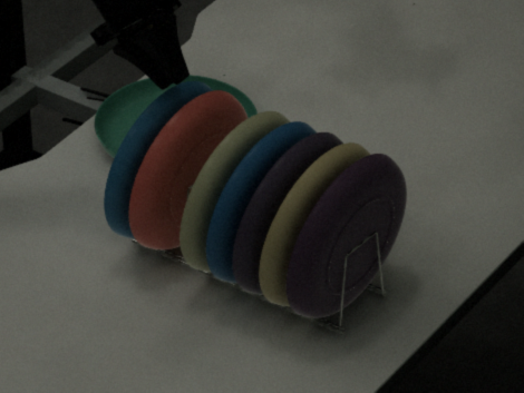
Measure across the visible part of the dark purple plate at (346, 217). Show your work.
Physical size ≈ 19.4 cm
Opposite edges: (300, 315), (393, 161)
Apparent size = √((393 - 300)² + (315 - 161)²) = 180 px
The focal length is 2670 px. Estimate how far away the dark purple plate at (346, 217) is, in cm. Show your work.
Distance = focal length · physical size / apparent size = 2670 · 19.4 / 180 = 287.8 cm
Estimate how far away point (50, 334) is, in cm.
293.7
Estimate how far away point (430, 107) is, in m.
3.275
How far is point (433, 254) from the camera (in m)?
3.033
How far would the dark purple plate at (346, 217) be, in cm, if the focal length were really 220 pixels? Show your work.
Distance = focal length · physical size / apparent size = 220 · 19.4 / 180 = 23.7 cm
